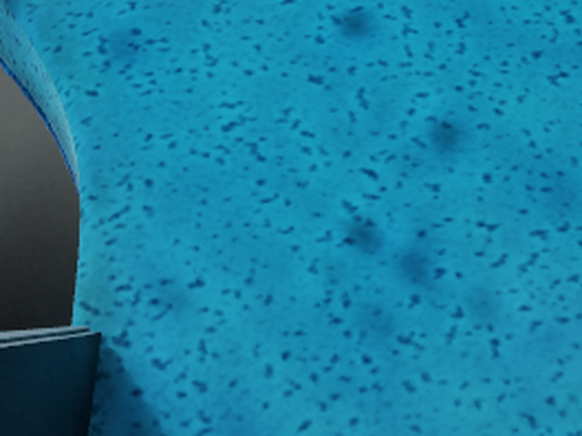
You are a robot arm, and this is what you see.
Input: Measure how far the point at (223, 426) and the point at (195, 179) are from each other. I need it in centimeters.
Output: 2.5
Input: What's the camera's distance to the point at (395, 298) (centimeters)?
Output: 11.5
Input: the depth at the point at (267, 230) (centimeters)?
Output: 11.8
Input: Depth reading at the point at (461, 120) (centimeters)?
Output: 12.5
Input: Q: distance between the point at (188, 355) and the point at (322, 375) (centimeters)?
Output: 1.2
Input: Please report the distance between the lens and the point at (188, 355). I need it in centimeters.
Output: 11.2
